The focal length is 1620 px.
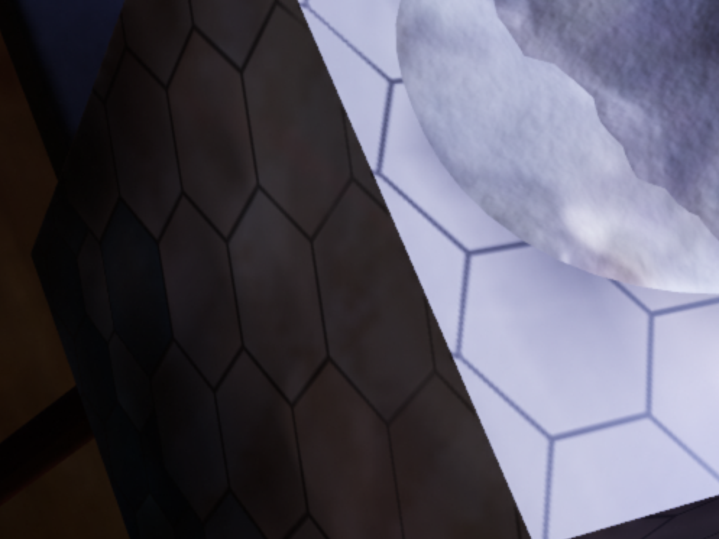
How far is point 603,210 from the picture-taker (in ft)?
0.693

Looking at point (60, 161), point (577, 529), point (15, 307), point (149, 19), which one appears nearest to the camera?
point (577, 529)

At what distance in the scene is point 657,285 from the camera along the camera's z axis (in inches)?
8.17

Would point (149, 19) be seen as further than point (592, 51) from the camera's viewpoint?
Yes

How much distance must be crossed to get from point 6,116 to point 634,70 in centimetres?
95.0

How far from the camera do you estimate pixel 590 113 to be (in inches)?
8.56

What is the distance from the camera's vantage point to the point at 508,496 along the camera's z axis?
0.180m

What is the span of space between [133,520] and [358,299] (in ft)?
0.351

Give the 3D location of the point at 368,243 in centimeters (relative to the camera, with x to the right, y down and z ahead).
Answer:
(0.1, -0.3, 19.8)

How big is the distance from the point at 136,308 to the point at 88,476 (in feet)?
2.514

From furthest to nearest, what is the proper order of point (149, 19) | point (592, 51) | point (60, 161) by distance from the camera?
point (60, 161) → point (149, 19) → point (592, 51)

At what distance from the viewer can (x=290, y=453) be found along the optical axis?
22.9 centimetres

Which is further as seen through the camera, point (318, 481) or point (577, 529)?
point (318, 481)

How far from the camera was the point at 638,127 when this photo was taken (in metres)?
0.217

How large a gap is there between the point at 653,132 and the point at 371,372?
0.051m

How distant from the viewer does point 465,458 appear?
0.612 ft

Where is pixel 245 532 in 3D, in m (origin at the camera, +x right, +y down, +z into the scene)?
(-0.018, 0.040, 0.248)

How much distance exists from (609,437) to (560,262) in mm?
23

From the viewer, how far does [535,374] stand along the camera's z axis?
0.618 ft

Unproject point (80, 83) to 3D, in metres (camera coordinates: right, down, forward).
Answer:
(-0.058, -0.039, 0.342)

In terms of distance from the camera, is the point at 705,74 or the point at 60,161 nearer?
the point at 705,74

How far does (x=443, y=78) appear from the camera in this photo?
0.699 ft

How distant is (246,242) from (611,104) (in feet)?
0.178
